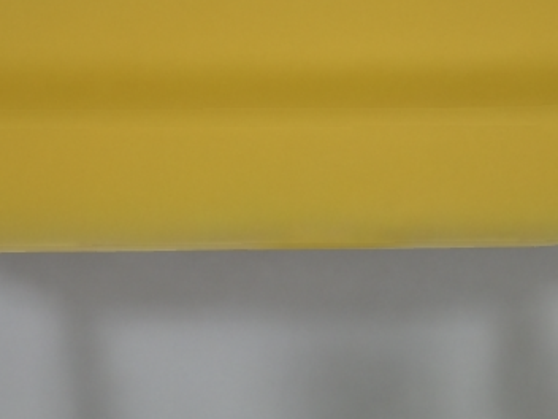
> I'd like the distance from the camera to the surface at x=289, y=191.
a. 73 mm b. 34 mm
a. 73 mm
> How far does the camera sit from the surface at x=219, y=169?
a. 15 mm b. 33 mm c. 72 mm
c. 72 mm
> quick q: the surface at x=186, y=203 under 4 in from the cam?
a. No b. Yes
b. Yes
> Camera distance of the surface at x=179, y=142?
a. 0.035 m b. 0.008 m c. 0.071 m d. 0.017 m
c. 0.071 m
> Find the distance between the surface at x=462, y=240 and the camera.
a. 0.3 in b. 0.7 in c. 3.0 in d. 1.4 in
c. 3.0 in
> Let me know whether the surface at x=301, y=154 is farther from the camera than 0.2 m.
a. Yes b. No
b. No
